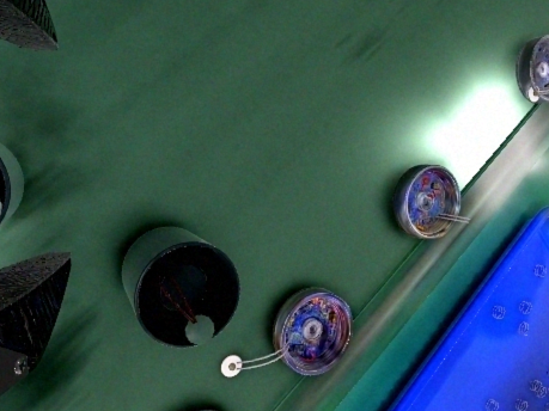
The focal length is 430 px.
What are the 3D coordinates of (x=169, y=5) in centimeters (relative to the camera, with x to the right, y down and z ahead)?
(-7.4, -14.1, 29.7)

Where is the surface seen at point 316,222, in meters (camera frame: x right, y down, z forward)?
(0.035, 0.015, 0.365)

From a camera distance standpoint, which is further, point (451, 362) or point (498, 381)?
point (498, 381)

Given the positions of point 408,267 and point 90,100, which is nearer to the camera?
point 90,100

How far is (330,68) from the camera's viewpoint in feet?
1.171

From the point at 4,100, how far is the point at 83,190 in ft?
0.232

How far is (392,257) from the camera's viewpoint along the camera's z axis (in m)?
0.404

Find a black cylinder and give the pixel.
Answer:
(199, 293)

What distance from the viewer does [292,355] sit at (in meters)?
0.362

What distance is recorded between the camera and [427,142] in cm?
41.0

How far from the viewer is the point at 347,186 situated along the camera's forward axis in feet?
1.230

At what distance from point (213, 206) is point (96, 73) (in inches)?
4.79

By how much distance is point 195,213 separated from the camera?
31.9 centimetres

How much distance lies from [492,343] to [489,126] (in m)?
0.231

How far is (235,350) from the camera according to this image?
1.126ft

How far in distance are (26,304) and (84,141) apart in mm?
171

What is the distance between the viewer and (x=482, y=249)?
1.476 feet
